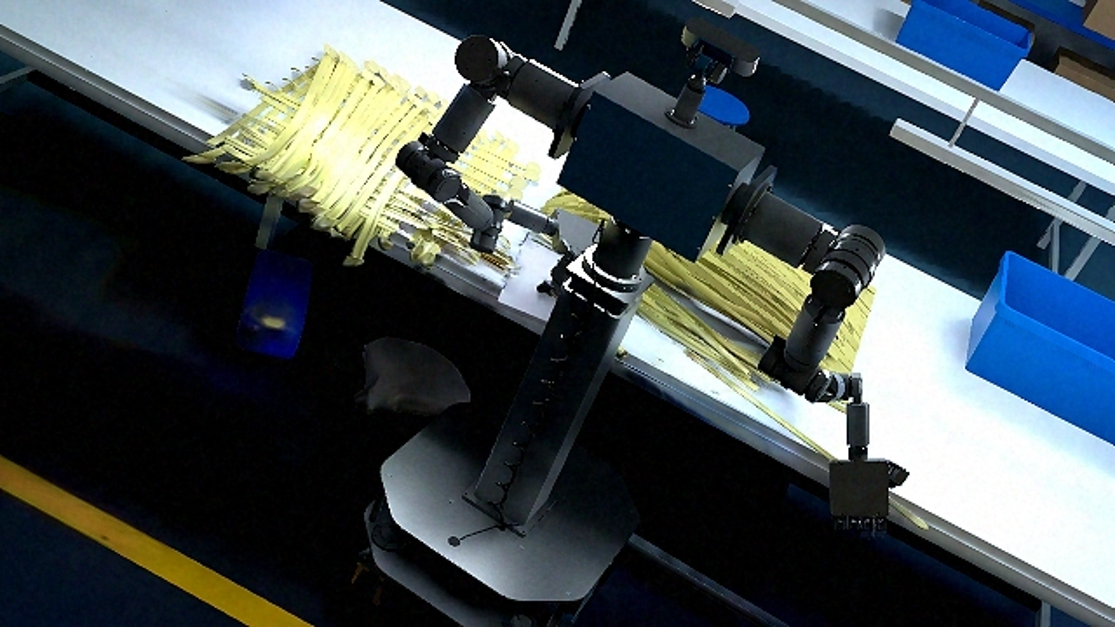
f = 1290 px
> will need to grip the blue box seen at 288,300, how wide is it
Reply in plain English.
The blue box seen at 288,300 is approximately 0.6 ft in width.
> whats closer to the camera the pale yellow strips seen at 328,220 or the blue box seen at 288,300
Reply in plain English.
Between the pale yellow strips seen at 328,220 and the blue box seen at 288,300, the lens is nearest to the pale yellow strips.
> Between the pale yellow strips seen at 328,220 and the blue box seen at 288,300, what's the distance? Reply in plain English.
The vector from the pale yellow strips seen at 328,220 to the blue box seen at 288,300 has a length of 1.9 ft.
